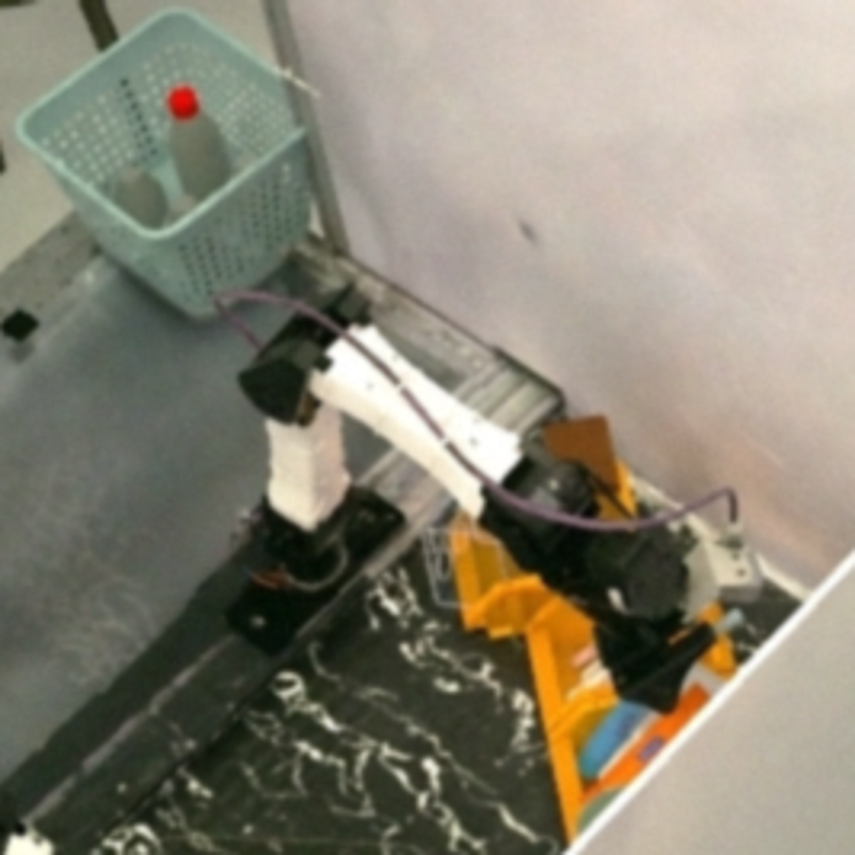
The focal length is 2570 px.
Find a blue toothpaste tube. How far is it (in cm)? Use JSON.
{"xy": [626, 725], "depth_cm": 229.5}
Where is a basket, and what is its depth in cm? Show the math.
Position in the image: (49, 120)
Endpoints: (104, 51), (270, 259)
Apparent span = √((270 - 104)² + (259 - 51)²) = 266 px
Actual span ≈ 28.2 cm
Distance from the camera = focal length · actual span / apparent span = 2570 · 28.2 / 266 = 272.5 cm
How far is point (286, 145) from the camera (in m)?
2.62
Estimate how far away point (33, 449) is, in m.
2.67
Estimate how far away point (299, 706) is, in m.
2.45
